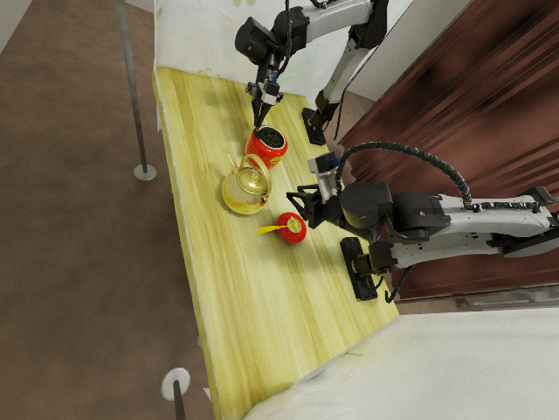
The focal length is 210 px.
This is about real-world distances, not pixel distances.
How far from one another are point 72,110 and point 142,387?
5.087 feet

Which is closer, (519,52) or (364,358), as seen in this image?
(364,358)

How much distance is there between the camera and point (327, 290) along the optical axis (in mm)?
617

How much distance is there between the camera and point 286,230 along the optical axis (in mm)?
615

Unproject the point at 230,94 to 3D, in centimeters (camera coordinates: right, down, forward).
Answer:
(-19.1, -44.6, 81.2)

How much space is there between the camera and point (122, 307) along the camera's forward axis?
970 mm

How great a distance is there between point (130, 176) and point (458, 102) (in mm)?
2084

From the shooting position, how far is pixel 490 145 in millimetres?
1193

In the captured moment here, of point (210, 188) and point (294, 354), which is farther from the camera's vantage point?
point (210, 188)

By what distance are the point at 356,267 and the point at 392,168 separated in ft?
4.50

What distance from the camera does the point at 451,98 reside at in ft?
4.56

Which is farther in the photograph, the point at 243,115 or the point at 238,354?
the point at 243,115

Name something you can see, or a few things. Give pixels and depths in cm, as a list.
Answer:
- red tea caddy lid [292,227]: 62.3 cm
- gold teapot lid [251,178]: 53.0 cm

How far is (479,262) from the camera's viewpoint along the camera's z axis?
123.2 centimetres

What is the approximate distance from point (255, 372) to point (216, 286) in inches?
7.89

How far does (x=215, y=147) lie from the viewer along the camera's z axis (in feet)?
2.20

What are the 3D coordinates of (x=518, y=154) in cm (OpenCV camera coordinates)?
(128.4, -29.8, 112.5)

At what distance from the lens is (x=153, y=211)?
1.21m
